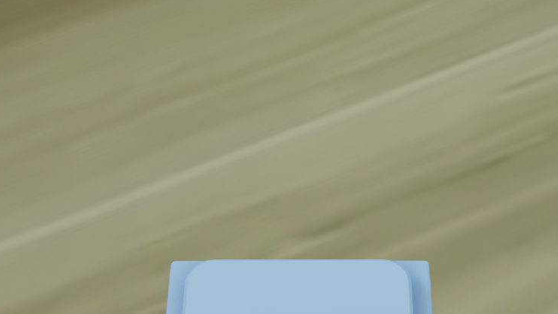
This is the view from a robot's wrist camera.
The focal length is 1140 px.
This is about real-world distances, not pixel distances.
The straight-line distance between the point at column 4, row 221 and the point at column 412, row 215 is 14.7 cm.
The camera depth at the point at column 521, row 130 is 43.1 cm.
The distance from the camera to the point at column 4, row 221 is 41.6 cm.
The estimated distance from the point at column 231, row 127 to the point at column 344, row 146 is 4.4 cm.
Of the point at column 412, row 215 and the point at column 231, row 13, nearest the camera position is the point at column 412, row 215.
In this image, the depth of the point at column 550, row 312 is roughly 38.3 cm.
